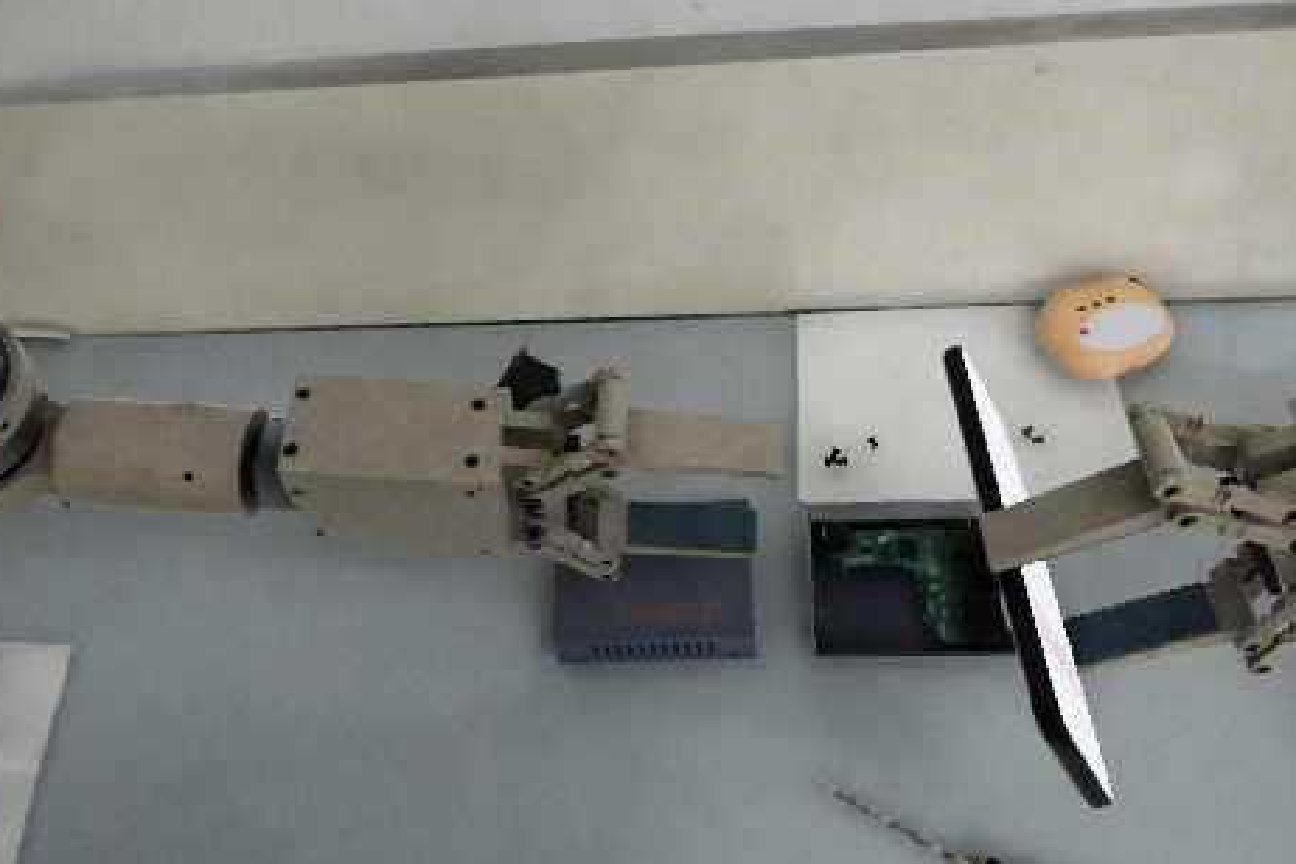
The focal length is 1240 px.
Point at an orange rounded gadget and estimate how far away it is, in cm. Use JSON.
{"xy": [1134, 332], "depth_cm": 64.3}
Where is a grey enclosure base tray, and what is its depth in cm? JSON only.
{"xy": [837, 598], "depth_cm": 60.2}
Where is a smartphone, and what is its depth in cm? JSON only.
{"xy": [1036, 646], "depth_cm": 39.2}
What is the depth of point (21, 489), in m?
0.480
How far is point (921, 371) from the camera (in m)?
0.677
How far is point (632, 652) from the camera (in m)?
0.586
